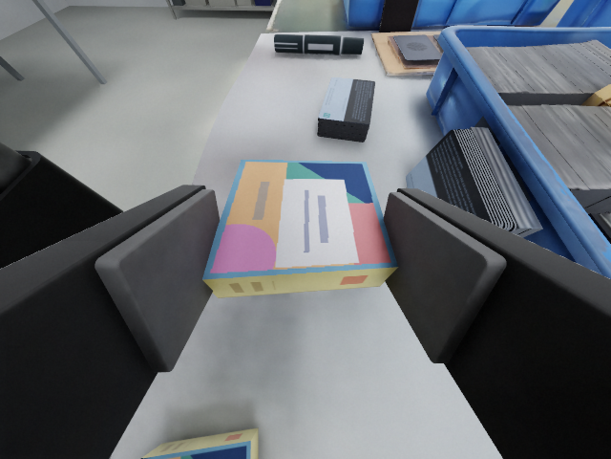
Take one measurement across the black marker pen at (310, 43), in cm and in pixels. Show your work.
True size ≈ 13.9 cm
Endpoints: (274, 42), (362, 46)
Size in pixels = √((362 − 274)² + (46 − 42)²) = 88 px
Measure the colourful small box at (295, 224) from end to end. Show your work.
True size ≈ 5.3 cm
Endpoints: (216, 230), (383, 218)
Size in pixels = √((383 − 216)² + (230 − 218)²) = 167 px
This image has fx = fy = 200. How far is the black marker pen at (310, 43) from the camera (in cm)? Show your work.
Distance from the camera = focal length × true size ÷ size in pixels = 200 × 13.9 ÷ 88 = 31.6 cm
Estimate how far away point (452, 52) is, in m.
0.19
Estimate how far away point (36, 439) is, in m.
0.02
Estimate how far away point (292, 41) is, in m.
0.31
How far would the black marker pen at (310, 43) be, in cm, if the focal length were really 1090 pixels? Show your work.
Distance from the camera = focal length × true size ÷ size in pixels = 1090 × 13.9 ÷ 88 = 172.2 cm
